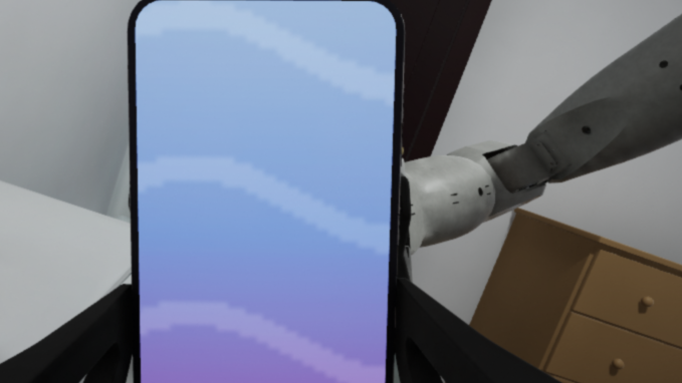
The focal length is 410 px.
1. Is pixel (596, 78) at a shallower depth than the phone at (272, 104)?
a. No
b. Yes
a
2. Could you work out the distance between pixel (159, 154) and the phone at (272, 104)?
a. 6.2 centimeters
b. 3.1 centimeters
b
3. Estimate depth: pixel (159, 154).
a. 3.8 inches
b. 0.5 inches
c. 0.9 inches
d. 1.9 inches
a
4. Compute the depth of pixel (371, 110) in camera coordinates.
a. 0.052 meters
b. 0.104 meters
b
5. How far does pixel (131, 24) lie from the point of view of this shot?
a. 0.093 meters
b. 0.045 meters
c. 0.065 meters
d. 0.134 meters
a
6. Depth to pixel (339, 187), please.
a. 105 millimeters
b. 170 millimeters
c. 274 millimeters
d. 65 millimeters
a
